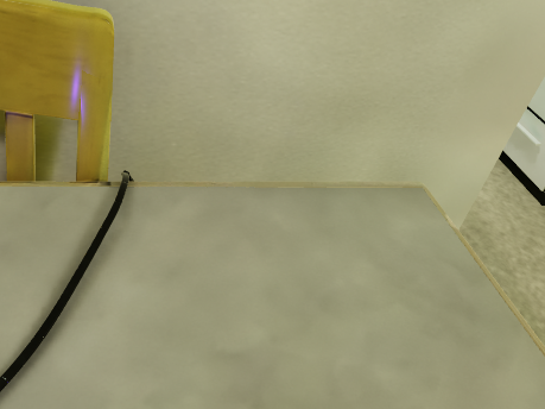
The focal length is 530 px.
Using depth, how far is pixel 471,300 from the black power cord @ 19,362? I need it in m. Number only.
Answer: 0.386
What depth would a depth sensor at the camera report for pixel 410,401? I need it in m. Number only.
Answer: 0.411
Tell me how far into the scene the black power cord @ 19,362 sits, measured from the camera. I need it in m. Number only.
Answer: 0.361
Where along the depth axis is pixel 130,310, counting from the camera? I need it in m. Number only.
Answer: 0.418
Estimate how far from the lens the wooden chair @ 7,43 is. I need it in m. Number only.
Answer: 0.478
If I'm looking through this camera, how far away is pixel 471,300? I need it in m. Number only.
Answer: 0.509
